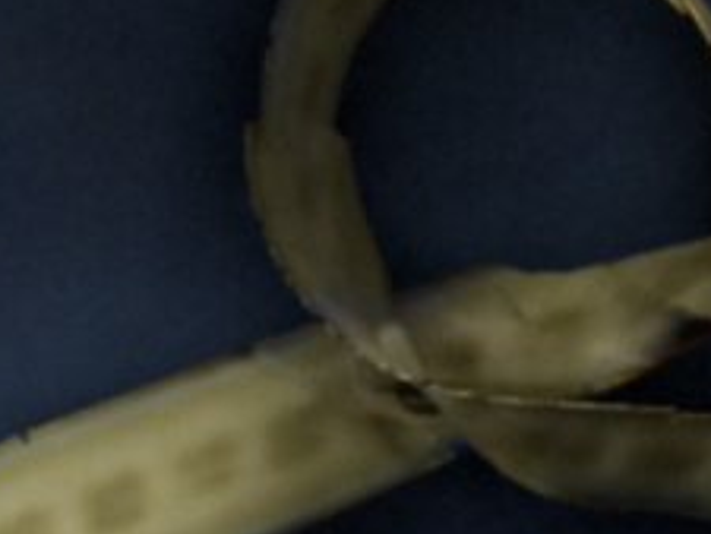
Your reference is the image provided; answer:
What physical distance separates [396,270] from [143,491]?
0.034 m

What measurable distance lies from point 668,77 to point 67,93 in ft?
0.198

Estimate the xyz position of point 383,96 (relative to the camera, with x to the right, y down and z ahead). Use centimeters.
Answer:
(0.3, -1.7, 17.6)

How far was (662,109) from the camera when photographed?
0.174 meters

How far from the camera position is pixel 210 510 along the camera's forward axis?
7.07 inches

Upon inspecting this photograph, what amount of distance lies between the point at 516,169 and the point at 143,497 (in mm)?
51

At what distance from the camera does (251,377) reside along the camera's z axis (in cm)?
17.8

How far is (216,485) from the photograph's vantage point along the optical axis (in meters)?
0.179

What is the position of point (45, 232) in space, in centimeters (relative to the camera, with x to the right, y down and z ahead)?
(-3.1, -0.4, 17.9)

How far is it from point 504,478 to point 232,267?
3.5 centimetres

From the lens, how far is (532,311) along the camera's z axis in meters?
0.176

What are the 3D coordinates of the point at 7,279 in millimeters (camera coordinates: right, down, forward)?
(-35, 1, 180)

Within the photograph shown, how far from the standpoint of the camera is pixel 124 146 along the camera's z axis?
0.584ft

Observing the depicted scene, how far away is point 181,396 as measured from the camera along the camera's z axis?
0.584 ft

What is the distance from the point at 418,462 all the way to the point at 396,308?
1.6 cm

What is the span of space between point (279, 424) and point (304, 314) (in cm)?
1.2

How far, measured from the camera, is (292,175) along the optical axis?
167 mm

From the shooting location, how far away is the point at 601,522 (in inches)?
7.06
